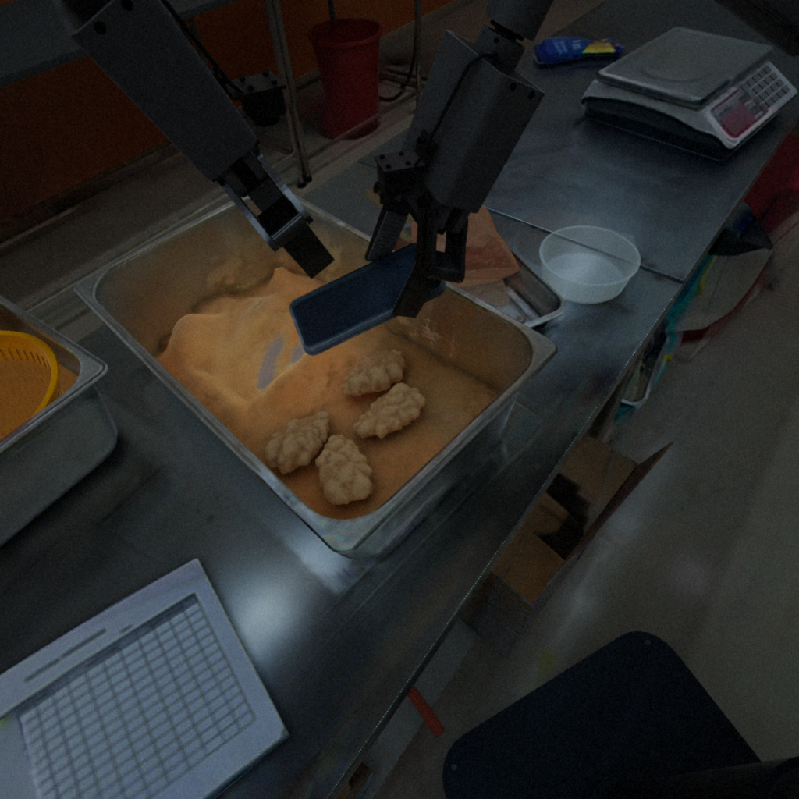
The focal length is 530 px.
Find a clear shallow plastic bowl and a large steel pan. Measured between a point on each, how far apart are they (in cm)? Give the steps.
Clear shallow plastic bowl: at (592, 267), depth ≈ 86.9 cm
Large steel pan: at (505, 347), depth ≈ 61.4 cm
Difference in the image plane ≈ 25.2 cm
Depth difference = 86.9 - 61.4 = 25.5 cm
Total distance = √(difference in the image plane² + depth difference²) = √(25.2² + 25.5²) = 35.9 cm
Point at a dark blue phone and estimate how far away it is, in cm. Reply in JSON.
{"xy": [322, 317], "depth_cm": 49.8}
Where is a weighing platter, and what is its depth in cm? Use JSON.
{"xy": [688, 72], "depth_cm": 108.4}
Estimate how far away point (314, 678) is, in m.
0.508
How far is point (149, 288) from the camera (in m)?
0.731
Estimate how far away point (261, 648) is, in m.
0.528
